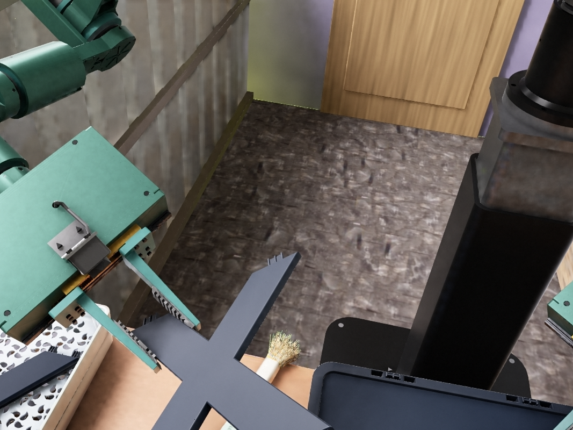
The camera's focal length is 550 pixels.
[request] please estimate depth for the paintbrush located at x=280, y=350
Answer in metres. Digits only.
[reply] 0.67
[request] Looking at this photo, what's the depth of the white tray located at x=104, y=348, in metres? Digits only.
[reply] 0.66
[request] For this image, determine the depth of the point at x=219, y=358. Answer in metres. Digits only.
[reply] 0.37
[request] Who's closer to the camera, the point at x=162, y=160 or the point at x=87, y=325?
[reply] point at x=87, y=325
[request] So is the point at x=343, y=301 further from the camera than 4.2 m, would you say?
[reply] No
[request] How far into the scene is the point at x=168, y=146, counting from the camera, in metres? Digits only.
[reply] 1.87
